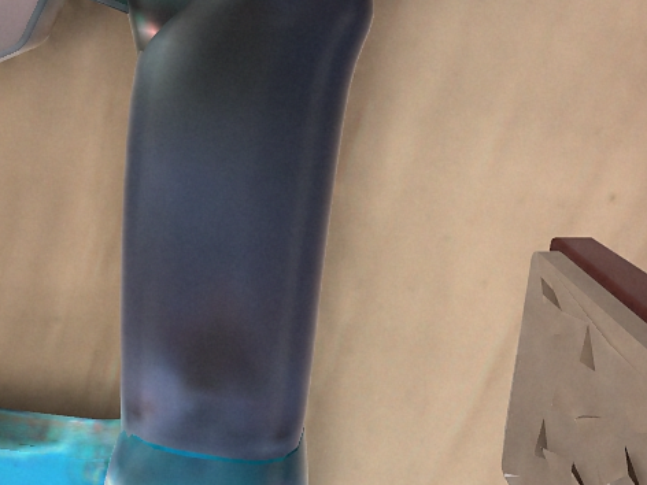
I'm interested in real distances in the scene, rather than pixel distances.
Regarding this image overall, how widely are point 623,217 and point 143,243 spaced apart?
0.10 m

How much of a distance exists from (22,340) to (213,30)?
0.09 m

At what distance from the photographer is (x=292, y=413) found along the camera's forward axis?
5.69 inches

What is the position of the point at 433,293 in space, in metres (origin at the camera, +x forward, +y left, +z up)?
(0.180, -0.024, -0.011)

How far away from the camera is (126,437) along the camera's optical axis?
0.15 meters

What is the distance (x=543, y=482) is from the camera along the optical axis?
0.07 meters

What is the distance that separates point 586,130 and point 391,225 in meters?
0.04

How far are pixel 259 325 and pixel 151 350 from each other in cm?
2.0

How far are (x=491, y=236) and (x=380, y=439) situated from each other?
0.177 ft

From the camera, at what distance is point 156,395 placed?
0.459 feet

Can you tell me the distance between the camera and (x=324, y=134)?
0.13 metres

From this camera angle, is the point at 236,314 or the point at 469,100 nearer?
the point at 236,314

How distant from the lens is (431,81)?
0.17 m

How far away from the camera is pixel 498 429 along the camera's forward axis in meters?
0.19

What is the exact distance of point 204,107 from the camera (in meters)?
0.12

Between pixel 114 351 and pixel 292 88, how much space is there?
8.6cm

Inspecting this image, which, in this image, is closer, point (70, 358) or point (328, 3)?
point (328, 3)

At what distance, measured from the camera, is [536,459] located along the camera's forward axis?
0.227ft

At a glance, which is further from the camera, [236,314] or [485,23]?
[485,23]

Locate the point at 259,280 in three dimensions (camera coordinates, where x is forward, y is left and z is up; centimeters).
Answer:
(13.2, 1.1, -0.6)

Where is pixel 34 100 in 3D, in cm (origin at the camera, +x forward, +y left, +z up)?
(16.1, 6.1, 3.0)
